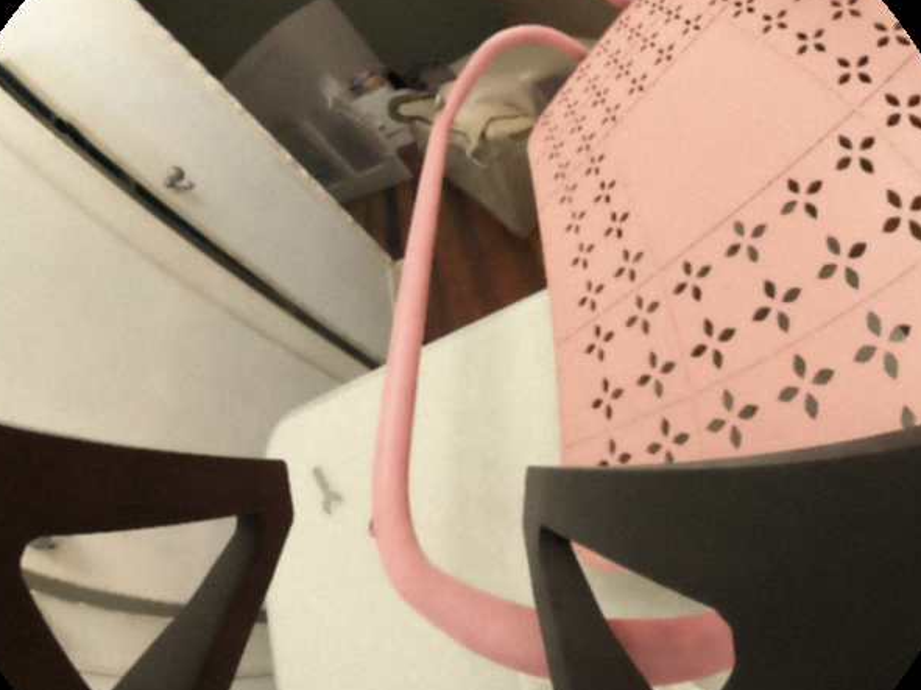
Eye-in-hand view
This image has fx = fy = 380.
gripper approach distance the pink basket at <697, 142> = 80 millimetres
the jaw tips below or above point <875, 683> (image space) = above
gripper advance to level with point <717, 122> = 68 millimetres
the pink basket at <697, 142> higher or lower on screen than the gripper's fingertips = higher
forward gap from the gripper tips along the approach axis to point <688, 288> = 71 millimetres
